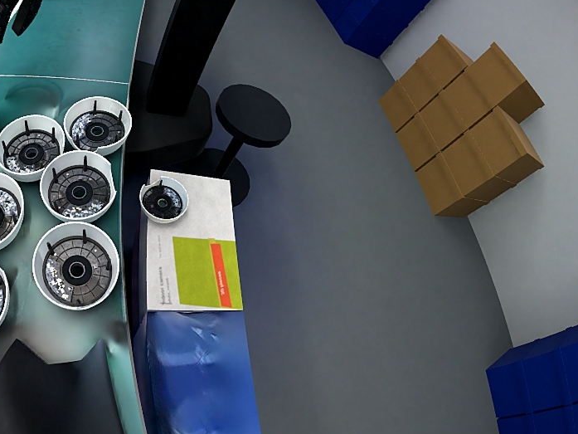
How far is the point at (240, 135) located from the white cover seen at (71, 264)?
81 cm

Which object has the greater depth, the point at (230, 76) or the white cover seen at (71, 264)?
the point at (230, 76)

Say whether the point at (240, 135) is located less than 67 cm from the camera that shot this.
nope

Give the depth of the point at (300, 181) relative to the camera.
178 cm

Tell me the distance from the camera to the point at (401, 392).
144 cm

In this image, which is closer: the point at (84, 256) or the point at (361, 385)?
the point at (84, 256)

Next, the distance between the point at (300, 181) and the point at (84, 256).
147 cm

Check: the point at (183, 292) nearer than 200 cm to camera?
yep

